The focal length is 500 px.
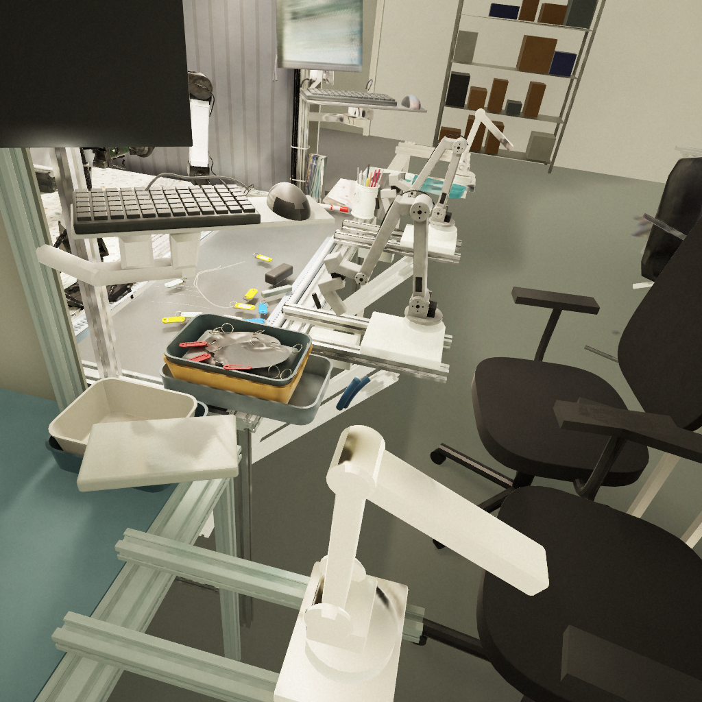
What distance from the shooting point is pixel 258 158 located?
189.6 centimetres

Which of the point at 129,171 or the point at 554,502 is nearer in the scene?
the point at 554,502

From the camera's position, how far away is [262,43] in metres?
1.678

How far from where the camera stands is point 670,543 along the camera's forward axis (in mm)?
1121

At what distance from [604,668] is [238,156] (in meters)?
1.861

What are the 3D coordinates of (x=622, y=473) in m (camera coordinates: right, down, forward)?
(0.697, 0.314, 1.290)

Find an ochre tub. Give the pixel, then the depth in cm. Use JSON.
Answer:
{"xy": [260, 391], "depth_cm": 87.7}

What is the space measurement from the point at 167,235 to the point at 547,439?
1.250 m

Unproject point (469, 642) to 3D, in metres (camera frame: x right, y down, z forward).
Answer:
(0.298, 0.731, 1.261)

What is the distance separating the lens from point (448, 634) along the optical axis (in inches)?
50.37

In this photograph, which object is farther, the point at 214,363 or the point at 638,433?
the point at 638,433

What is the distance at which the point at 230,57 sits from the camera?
1.724m

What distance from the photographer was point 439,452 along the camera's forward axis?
1863 mm

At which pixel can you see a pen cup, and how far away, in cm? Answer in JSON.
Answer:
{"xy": [362, 196], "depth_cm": 177.5}

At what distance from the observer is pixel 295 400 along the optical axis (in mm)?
956

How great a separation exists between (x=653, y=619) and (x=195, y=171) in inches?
65.61

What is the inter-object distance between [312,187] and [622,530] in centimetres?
147.0

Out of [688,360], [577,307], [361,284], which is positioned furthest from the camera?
[577,307]

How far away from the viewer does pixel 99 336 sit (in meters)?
0.904
